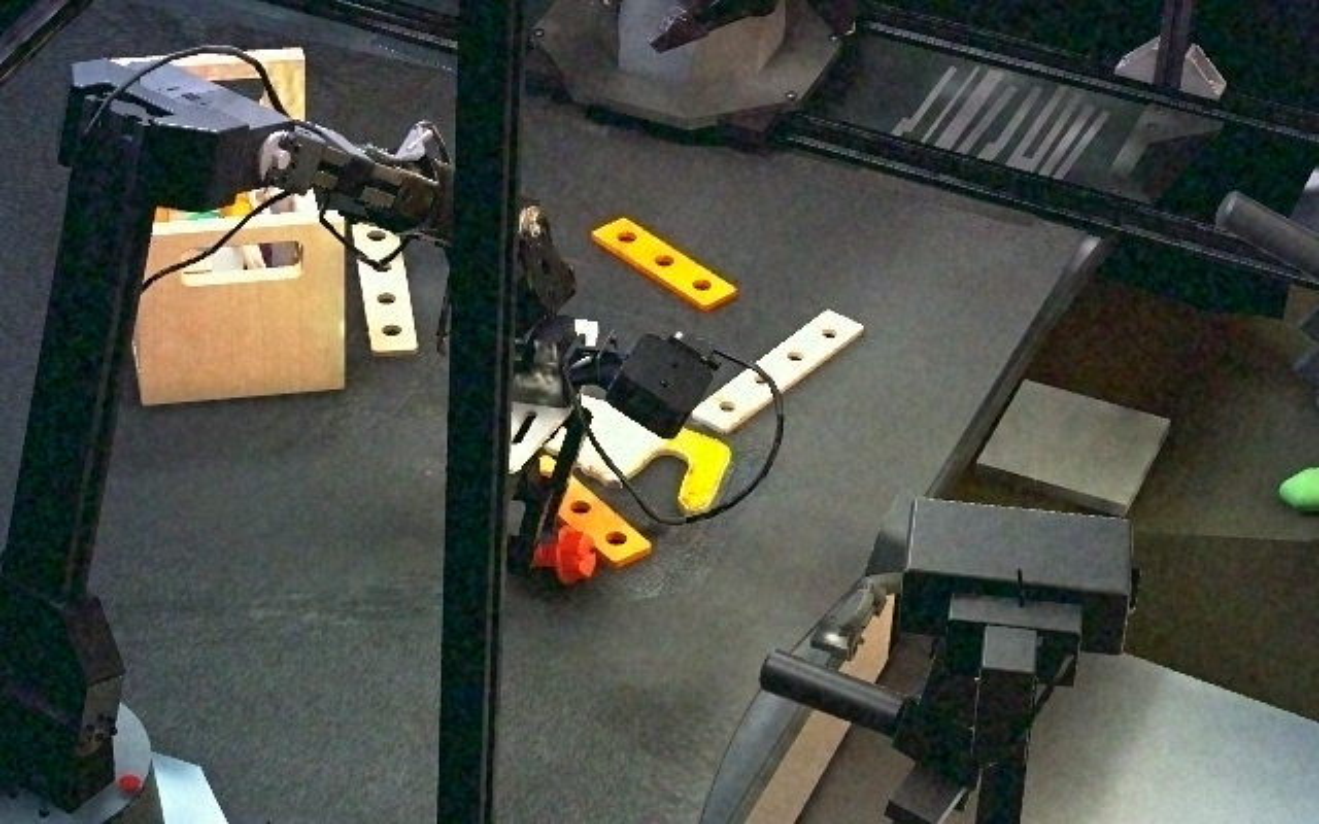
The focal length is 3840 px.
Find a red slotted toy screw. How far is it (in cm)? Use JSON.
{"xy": [567, 565], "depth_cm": 224.3}
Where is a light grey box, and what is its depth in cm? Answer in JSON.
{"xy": [1085, 439], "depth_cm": 270.5}
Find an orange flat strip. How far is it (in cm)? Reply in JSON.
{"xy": [670, 275], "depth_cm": 251.4}
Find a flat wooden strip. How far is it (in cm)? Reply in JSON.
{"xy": [376, 287], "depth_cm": 248.4}
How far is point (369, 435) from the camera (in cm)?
236.6
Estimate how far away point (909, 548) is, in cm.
166.7
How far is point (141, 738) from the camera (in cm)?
197.5
